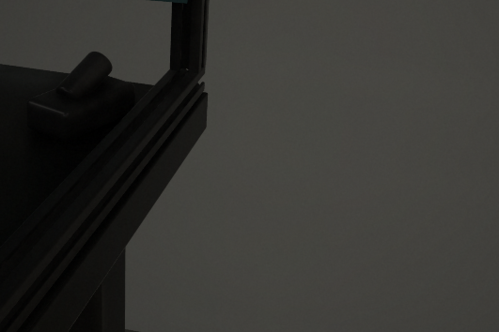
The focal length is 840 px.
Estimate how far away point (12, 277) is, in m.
0.33
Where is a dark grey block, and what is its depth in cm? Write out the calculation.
Location: (93, 106)
Endpoints: (62, 81), (97, 127)
Size in the image = sqrt((97 - 62)**2 + (127 - 81)**2) = 58 px
Physical size ~ 3.4 cm
Distance = focal length * physical size / size in the image = 840 * 3.4 / 58 = 49.2 cm
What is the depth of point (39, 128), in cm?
48.9
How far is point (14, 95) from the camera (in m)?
0.55
